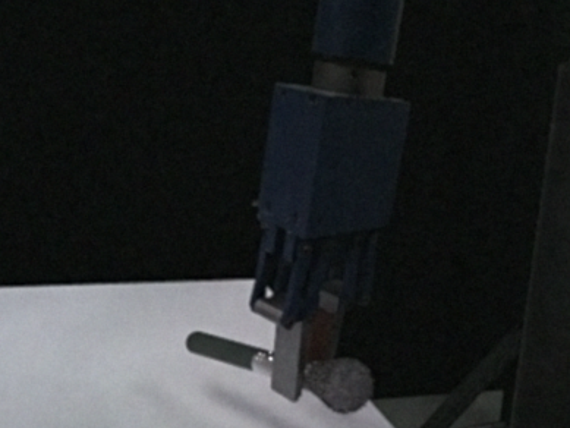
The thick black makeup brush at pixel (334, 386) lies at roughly 16 inches from the camera.
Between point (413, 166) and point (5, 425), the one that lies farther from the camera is point (413, 166).
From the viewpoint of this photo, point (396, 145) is 16 inches away.
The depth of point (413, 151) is 73 inches.
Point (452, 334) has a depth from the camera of 79 inches.
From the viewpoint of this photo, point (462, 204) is 76 inches away.
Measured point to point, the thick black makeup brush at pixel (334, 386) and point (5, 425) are 9 inches apart.
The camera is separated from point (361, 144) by 15 inches.
